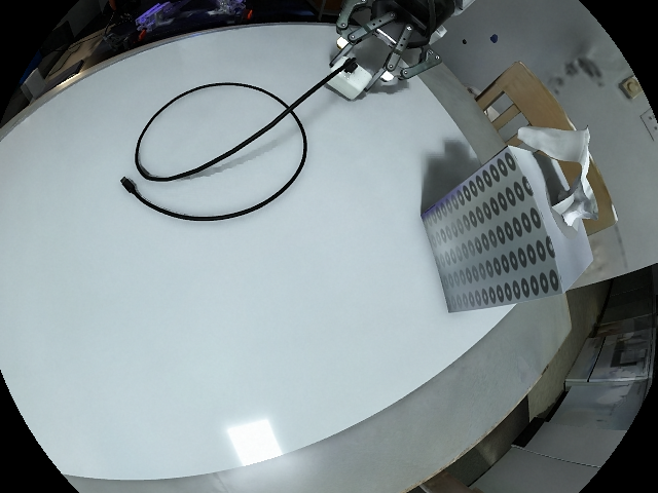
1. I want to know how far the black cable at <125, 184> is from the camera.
~17.3 cm
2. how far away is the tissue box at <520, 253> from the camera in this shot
~13.4 cm
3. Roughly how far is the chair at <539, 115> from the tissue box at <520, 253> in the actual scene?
~50.8 cm
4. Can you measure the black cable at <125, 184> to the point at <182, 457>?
~25.7 cm
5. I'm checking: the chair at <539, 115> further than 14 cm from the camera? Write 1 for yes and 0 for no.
1
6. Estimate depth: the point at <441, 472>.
~17.7 cm
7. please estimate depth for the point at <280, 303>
~18.6 cm
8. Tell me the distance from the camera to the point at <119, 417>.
~11.6 cm
